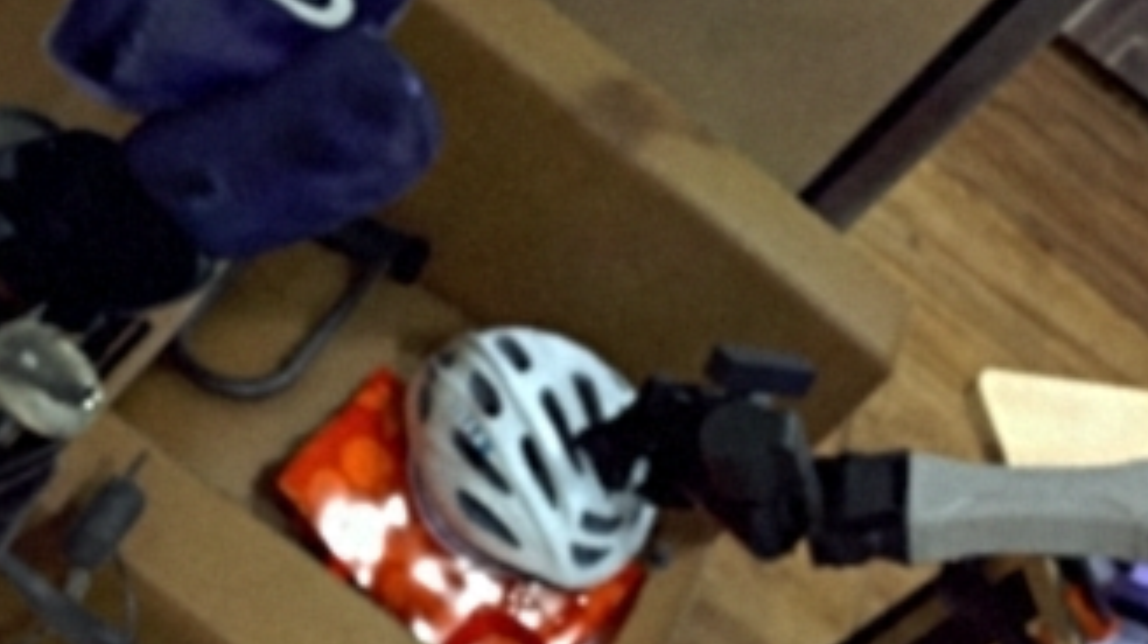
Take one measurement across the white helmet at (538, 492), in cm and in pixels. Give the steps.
Actual span ≈ 22.5 cm
Edges: (500, 329), (562, 591)
Span in pixels = √((562 − 500)² + (591 − 329)²) = 269 px
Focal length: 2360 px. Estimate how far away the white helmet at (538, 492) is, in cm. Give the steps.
Distance from the camera = focal length × actual span ÷ span in pixels = 2360 × 22.5 ÷ 269 = 197.4 cm
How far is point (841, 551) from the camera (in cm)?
169.7
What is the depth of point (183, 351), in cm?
193.7
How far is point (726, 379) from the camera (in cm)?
173.0
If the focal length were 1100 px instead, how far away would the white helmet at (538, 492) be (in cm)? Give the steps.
Distance from the camera = focal length × actual span ÷ span in pixels = 1100 × 22.5 ÷ 269 = 92.0 cm
